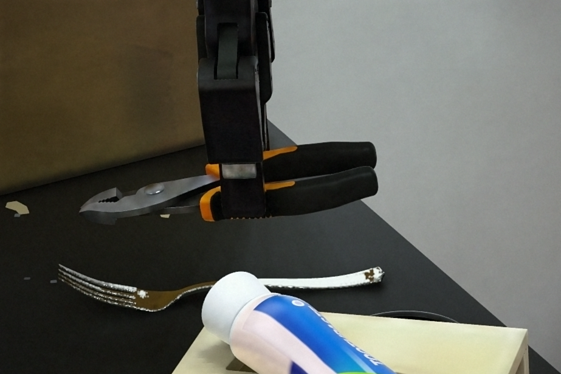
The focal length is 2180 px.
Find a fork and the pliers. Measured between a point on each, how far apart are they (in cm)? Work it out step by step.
Fork: at (152, 305), depth ≈ 127.0 cm
Pliers: at (302, 195), depth ≈ 110.2 cm
Difference in the image plane ≈ 10.9 cm
Depth difference = 127.0 − 110.2 = 16.8 cm
Distance = √(difference in the image plane² + depth difference²) = √(10.9² + 16.8²) = 20.0 cm
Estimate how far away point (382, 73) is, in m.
2.047
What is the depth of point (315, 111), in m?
2.031
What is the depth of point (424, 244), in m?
2.141
